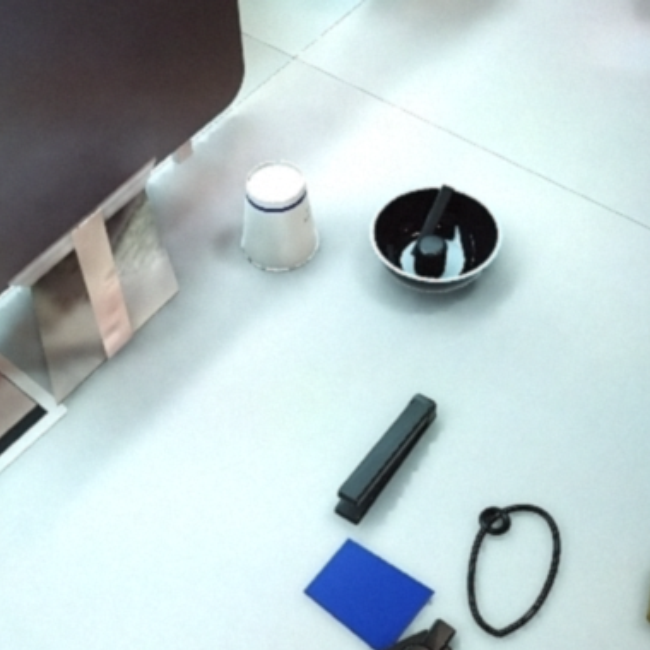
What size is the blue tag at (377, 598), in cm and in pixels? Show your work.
Actual size ≈ 7.7 cm
Edge pixels: (330, 560), (408, 624)
Apparent size = sqrt((408 - 330)^2 + (624 - 560)^2) = 101 px
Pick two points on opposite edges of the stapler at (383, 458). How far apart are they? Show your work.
Actual size ≈ 12.8 cm
Edge pixels: (341, 516), (427, 398)
Apparent size = sqrt((427 - 341)^2 + (516 - 398)^2) = 146 px
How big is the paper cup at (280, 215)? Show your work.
Actual size ≈ 10.7 cm
Edge pixels: (280, 160), (280, 271)
Apparent size = 271 - 160 = 111 px
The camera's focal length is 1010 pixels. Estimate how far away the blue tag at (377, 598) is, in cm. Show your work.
Distance from the camera = focal length * actual size / apparent size = 1010 * 7.7 / 101 = 77.0 cm
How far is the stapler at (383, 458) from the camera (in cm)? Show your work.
Distance from the camera = focal length * actual size / apparent size = 1010 * 12.8 / 146 = 88.5 cm
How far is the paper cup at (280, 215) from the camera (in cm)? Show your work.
Distance from the camera = focal length * actual size / apparent size = 1010 * 10.7 / 111 = 97.4 cm
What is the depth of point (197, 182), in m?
1.08
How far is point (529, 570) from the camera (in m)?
0.79
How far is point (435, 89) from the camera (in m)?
1.12
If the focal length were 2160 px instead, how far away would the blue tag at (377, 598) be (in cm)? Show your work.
Distance from the camera = focal length * actual size / apparent size = 2160 * 7.7 / 101 = 164.7 cm
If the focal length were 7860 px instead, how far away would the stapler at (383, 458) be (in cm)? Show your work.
Distance from the camera = focal length * actual size / apparent size = 7860 * 12.8 / 146 = 689.1 cm
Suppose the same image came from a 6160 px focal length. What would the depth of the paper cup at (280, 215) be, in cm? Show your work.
Distance from the camera = focal length * actual size / apparent size = 6160 * 10.7 / 111 = 593.8 cm
